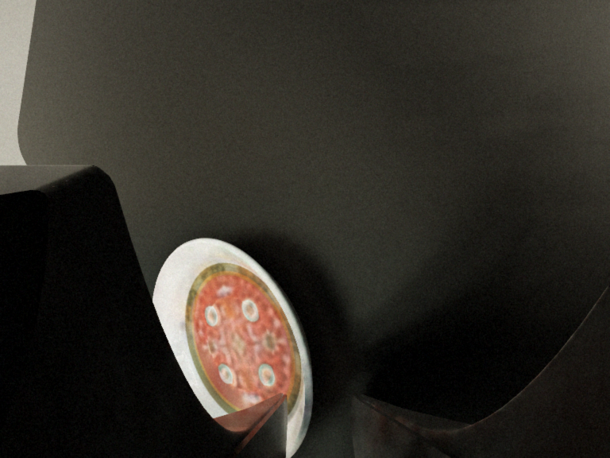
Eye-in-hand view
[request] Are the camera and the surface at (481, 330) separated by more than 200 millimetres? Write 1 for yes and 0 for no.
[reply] 0
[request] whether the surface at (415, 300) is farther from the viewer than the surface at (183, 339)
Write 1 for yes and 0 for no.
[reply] 0
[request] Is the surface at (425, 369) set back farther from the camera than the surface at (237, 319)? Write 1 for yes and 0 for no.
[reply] 0
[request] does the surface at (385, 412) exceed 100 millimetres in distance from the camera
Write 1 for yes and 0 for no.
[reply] 0
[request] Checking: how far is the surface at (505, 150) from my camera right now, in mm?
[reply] 87
